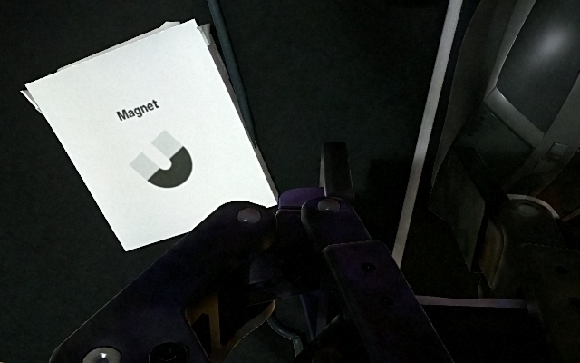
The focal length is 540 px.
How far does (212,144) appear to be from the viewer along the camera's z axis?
0.804ft

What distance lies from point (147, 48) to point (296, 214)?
128 mm

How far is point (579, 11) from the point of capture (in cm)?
17.3

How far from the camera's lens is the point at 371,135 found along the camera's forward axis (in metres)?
0.252

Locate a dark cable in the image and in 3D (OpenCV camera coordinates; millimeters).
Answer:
(223, 35), at (-28, -62, 230)

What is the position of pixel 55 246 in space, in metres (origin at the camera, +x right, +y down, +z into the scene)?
(-0.125, 0.035, 0.288)

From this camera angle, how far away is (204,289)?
100 mm

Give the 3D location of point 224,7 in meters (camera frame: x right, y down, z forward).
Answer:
(-0.028, -0.074, 0.229)

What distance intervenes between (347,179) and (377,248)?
0.042 meters

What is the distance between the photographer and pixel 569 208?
0.216m

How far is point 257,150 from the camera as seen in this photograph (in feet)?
0.834

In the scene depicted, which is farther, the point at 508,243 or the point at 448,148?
the point at 448,148

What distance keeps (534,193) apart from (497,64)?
55mm

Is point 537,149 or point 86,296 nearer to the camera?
point 537,149

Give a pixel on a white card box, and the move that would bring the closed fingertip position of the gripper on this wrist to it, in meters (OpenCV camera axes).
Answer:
[172,118], offset (-0.085, -0.025, 0.068)

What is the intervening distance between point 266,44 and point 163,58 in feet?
0.146

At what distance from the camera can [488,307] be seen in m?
0.098

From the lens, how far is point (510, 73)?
0.600ft

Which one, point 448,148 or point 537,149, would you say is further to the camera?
point 448,148
